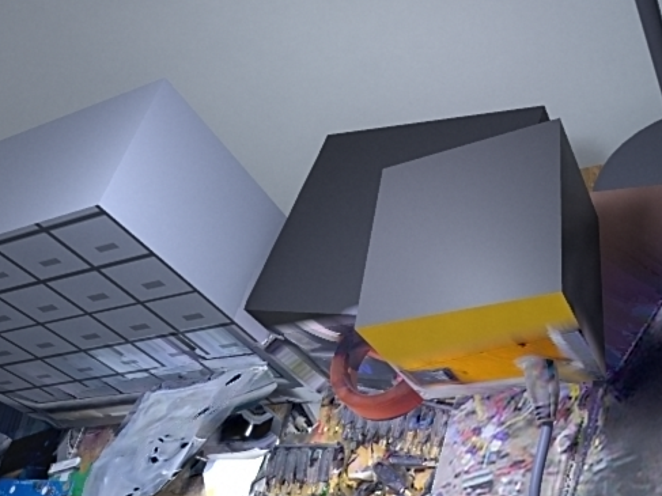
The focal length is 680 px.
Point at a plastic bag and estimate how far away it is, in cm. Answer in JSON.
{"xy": [142, 459], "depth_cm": 55.8}
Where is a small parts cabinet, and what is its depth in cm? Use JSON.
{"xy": [80, 267], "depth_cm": 45.6}
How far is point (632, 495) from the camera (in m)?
0.29
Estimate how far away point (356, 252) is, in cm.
48.2
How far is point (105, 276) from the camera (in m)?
0.46
